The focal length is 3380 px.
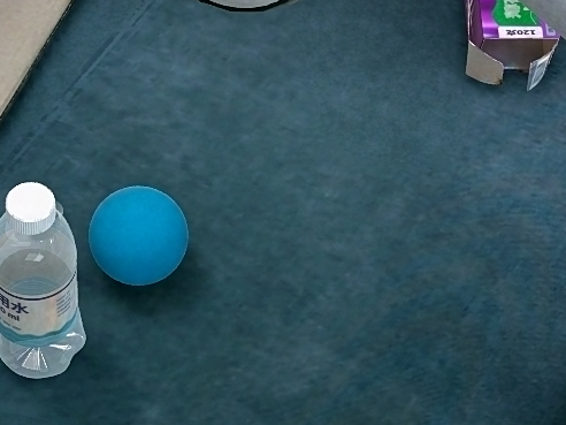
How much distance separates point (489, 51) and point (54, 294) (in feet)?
1.340

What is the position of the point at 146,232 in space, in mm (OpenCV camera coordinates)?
(-88, 13, 2180)

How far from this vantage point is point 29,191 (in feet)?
6.790

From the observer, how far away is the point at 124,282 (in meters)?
2.205

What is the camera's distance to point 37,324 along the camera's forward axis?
212.8 centimetres

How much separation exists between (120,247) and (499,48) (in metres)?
0.336

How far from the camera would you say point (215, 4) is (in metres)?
1.785

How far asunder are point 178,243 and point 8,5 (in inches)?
9.87

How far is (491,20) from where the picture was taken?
2312 mm

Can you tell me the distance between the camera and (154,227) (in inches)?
85.90

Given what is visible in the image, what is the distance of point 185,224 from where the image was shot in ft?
7.238

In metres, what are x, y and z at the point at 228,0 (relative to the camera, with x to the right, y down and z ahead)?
(-0.029, -0.111, 1.774)

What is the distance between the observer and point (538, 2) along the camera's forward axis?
181.5cm

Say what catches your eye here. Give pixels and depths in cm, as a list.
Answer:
- blue ball (140,227): 218.0 cm
- clear plastic water bottle (46,275): 209.0 cm
